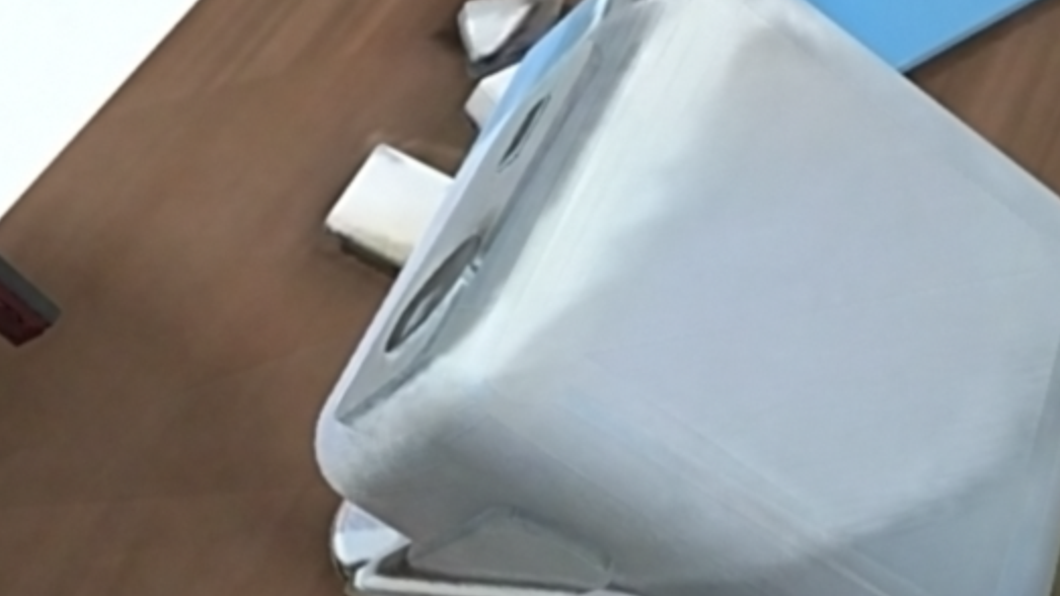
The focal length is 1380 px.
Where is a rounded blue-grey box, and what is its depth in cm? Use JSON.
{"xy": [607, 365], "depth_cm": 31.8}
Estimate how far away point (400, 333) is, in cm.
34.6
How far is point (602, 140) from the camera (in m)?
0.340
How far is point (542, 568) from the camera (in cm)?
34.5
